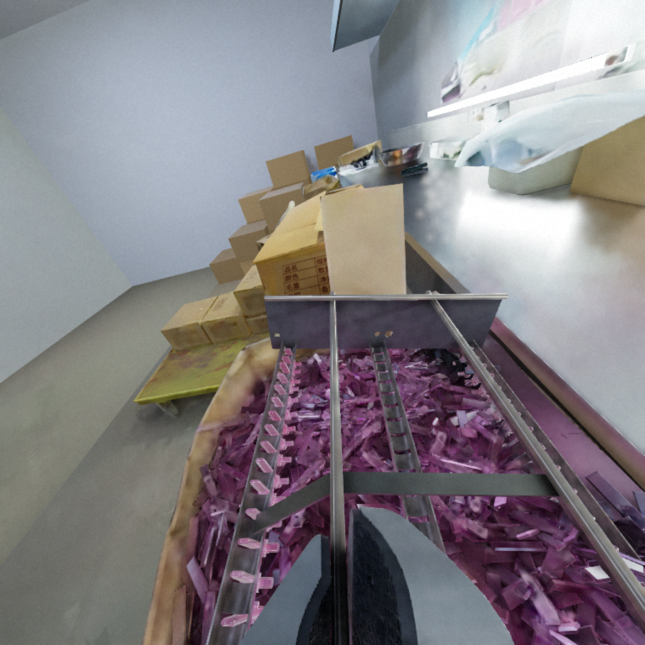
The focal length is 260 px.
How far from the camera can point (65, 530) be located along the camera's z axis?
45.92 inches

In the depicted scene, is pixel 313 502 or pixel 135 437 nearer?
pixel 313 502

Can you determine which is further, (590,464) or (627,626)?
(590,464)

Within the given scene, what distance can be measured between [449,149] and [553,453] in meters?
1.403

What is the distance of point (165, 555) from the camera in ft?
0.591

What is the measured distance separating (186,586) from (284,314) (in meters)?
0.207

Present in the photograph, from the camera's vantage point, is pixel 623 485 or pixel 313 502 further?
pixel 623 485

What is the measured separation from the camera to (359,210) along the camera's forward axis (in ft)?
1.133

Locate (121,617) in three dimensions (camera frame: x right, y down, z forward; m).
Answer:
(-0.680, 0.998, 0.869)

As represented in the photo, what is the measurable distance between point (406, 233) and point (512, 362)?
1.283ft

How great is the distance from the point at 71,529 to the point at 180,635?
163.3 centimetres

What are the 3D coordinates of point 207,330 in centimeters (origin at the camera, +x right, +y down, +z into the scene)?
(-77.3, 5.3, 172.3)

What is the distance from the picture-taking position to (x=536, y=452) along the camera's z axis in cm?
10.8

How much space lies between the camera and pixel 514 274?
33.2 centimetres

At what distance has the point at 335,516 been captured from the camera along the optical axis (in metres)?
0.090

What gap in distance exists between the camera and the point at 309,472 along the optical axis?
0.638ft

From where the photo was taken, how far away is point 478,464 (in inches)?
6.71
